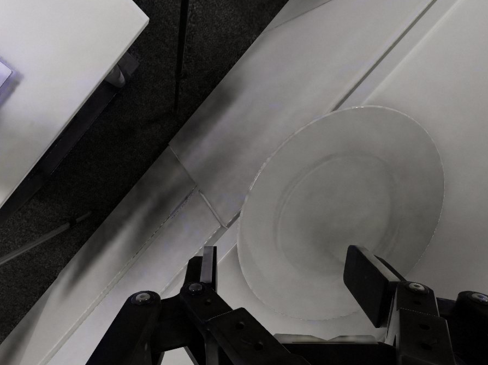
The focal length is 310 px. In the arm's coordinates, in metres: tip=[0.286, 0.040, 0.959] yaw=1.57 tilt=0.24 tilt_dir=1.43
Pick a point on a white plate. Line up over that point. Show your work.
White plate: pixel (375, 168)
Spot straight below the gripper: (156, 120)
Offset right in the image ≈ 0.175 m
Offset up in the image ≈ 0.007 m, ignoring height (the point only appears below the landing spot because of the viewpoint)
Image right, in the arm's axes = (cos(yaw), sin(yaw)) = (cos(1.57), sin(1.57)) = (0.001, 1.000)
Image up, in the arm's axes = (-sin(yaw), cos(yaw)) = (-1.000, 0.001)
Move = offset right · image right + offset up · image up = 0.175 · (0.001, 1.000) + 0.007 · (-1.000, 0.001) = (-0.007, 0.175) m
Target = tip + move = (0.286, 0.040) + (-0.007, 0.175) = (0.279, 0.215) m
Distance to move = √((-0.007)² + 0.175²) = 0.175 m
Lined up already (within 0.02 m)? 0.175 ≥ 0.02, so no
